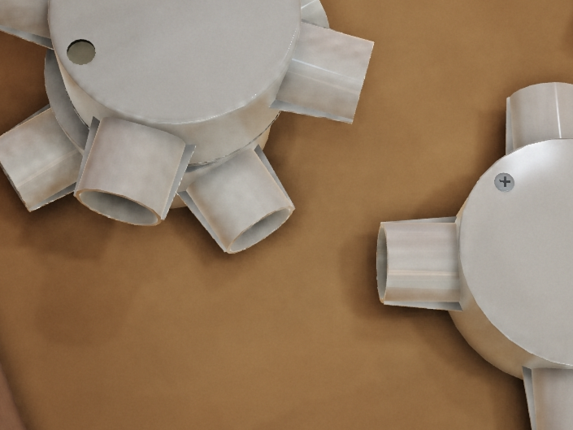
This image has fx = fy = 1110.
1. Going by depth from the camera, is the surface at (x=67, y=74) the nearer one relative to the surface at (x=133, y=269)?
Yes.
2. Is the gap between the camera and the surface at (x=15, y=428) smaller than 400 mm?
Yes.
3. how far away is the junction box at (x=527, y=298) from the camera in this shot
~285 mm.
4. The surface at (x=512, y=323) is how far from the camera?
~282 mm.
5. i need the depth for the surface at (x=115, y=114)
~266 mm.
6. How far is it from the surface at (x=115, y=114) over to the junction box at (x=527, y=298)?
~114 mm.
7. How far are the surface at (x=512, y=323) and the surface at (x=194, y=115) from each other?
~96 mm.
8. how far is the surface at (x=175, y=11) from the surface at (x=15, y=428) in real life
~112 mm.
